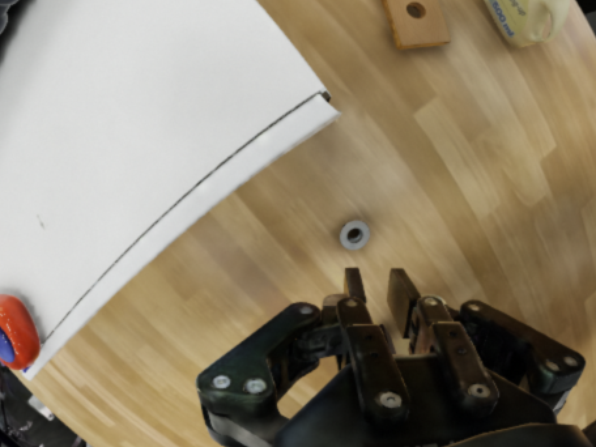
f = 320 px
Measured from the camera, point 510,26 is 0.18 m away.
In this image, the depth of the brown wooden block at 430,11 is roughly 0.19 m.
In terms of distance to the camera, between point 183,279 and point 364,3 the larger belongs to point 183,279.
Looking through the camera, the gray nut at 347,243 is about 0.24 m away.
The cream yellow bottle at 519,9 and the gray nut at 347,243 are 0.22 m apart.
In this image, the depth of the cream yellow bottle at 519,9 is roughly 0.15 m.
